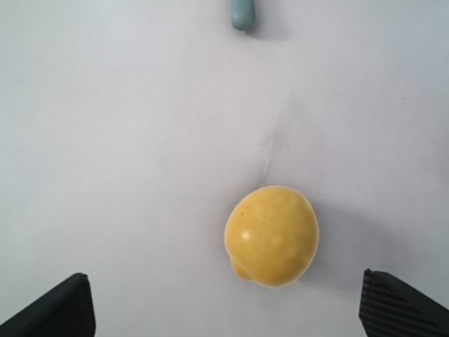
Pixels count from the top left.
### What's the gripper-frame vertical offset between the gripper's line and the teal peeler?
6.1 inches up.

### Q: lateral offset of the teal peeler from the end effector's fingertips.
0.7 inches right.

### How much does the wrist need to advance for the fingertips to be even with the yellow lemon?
1.9 inches.

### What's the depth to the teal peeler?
8.1 inches.

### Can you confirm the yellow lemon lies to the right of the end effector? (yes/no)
Yes.

